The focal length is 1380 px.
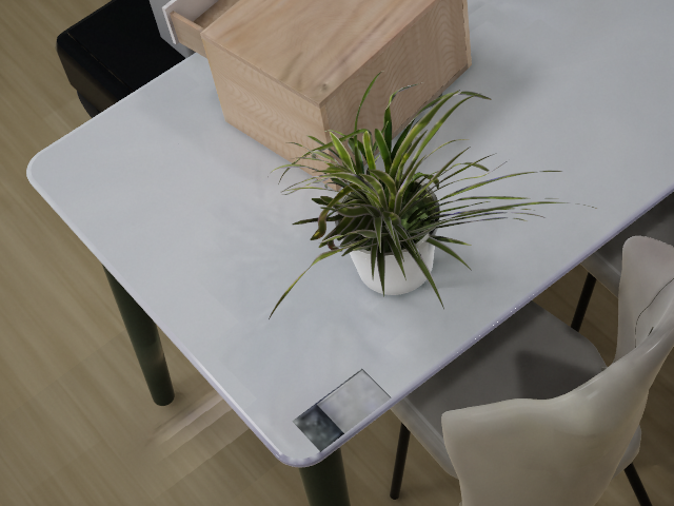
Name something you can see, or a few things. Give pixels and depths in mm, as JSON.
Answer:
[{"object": "green spider plant", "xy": [368, 227], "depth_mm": 1974}]

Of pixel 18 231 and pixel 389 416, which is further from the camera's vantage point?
pixel 18 231

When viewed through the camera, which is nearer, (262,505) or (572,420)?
(572,420)

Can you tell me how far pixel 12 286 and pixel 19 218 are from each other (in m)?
0.199

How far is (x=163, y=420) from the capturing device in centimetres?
289.4

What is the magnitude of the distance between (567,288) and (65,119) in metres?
1.344

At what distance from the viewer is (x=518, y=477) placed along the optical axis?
1916 mm

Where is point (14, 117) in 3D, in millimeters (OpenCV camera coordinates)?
(-819, -343, 3489)

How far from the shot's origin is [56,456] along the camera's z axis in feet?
9.431

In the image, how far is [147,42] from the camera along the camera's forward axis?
320.7 centimetres

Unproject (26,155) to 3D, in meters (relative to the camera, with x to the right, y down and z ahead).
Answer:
(-0.768, -0.241, 3.404)

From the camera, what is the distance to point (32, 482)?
284.6 centimetres

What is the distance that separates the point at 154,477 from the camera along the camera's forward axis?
2.816 metres

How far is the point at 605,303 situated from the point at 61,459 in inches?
46.87

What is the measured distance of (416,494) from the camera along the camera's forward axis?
2714 mm

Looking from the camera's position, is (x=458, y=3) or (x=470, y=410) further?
(x=458, y=3)

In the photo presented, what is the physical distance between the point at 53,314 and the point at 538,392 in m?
1.274

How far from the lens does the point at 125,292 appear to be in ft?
8.407
